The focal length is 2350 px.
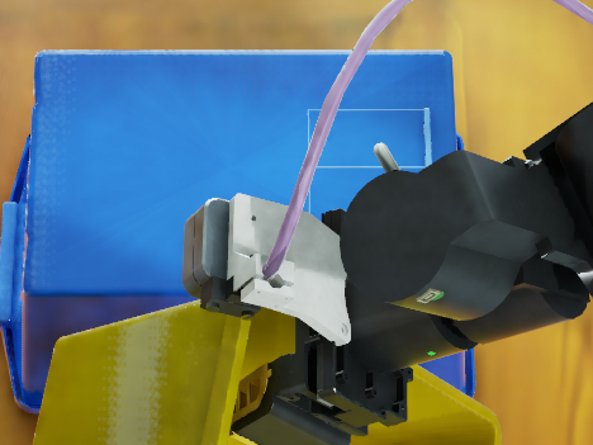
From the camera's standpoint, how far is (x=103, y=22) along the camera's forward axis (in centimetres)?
174.8

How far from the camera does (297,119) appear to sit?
5.062 feet

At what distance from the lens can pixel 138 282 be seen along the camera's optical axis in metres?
1.485

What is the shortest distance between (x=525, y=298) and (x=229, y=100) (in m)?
0.535

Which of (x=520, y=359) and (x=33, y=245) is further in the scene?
(x=520, y=359)

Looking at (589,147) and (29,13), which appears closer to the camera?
(589,147)

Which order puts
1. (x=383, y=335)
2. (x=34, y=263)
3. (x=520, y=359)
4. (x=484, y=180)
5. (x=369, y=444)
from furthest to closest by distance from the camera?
(x=520, y=359) > (x=34, y=263) > (x=369, y=444) > (x=383, y=335) > (x=484, y=180)

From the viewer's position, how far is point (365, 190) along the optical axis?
3.319 ft

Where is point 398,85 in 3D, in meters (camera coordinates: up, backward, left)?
(0.090, -1.557, -0.067)

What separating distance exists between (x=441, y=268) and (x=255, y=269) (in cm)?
9.4

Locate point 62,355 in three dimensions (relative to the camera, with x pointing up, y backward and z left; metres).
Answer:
(-0.068, -1.200, 0.119)

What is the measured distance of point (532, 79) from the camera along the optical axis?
1.731 metres

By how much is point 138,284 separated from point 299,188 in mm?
480

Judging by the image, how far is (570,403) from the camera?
1609mm

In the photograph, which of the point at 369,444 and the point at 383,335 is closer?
the point at 383,335

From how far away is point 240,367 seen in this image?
1.099m

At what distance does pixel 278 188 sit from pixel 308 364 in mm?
432

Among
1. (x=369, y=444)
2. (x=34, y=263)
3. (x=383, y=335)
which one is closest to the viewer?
(x=383, y=335)

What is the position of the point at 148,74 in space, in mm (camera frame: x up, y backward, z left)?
(98, -1558, 98)

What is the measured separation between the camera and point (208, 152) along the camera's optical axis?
153.0 centimetres

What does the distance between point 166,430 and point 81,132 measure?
451mm

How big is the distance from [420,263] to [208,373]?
6.56 inches

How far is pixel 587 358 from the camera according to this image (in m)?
1.625
